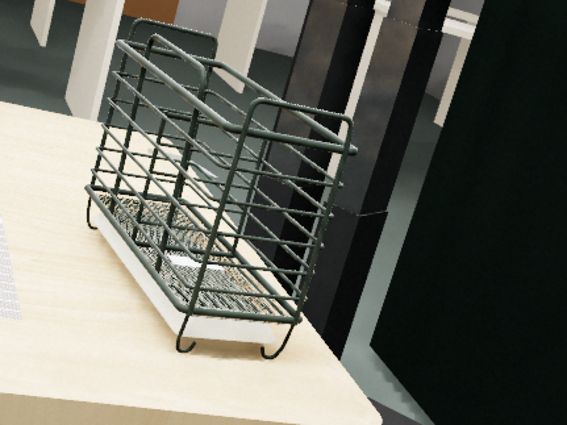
For this image, determine the depth of the black wire basket located at x=199, y=286. Measure in inches. Roughly is fine. -> 22
Estimate the distance from the camera to pixel x=305, y=94. Measure in inches. Roughly is fine. -> 50
Is it the case that pixel x=155, y=270 lies farther from the camera than pixel x=401, y=23? -> no
Estimate depth: pixel x=112, y=223. Measure in inches. Roughly is fine. -> 26
Okay, pixel x=311, y=315 versus pixel x=92, y=255: which one's closer to the camera? -> pixel x=92, y=255
Pixel x=312, y=87 is how far from the camera? Measure in inches. Roughly is fine. -> 50
